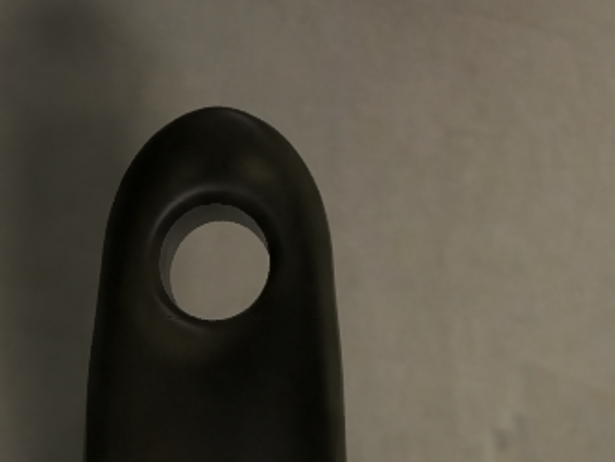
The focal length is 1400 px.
farther from viewpoint point (257, 209) vs point (401, 283): point (401, 283)
lens-to-point (335, 154) distance: 0.324 m
camera range to point (331, 411): 0.174 m
distance from camera to point (69, 376): 0.296 m
est. distance point (257, 209) to point (331, 411): 0.027 m
